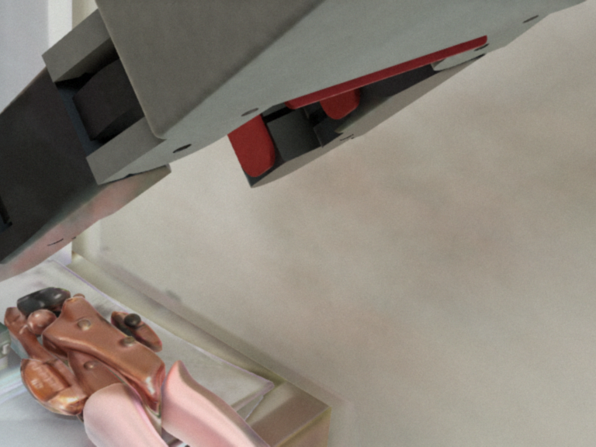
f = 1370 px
pixel <346, 43>-to-pixel <76, 80> depth gap	7 centimetres
camera depth of pixel <154, 46>	33 centimetres
pixel <36, 355> or pixel <36, 223> nearer camera	pixel <36, 223>
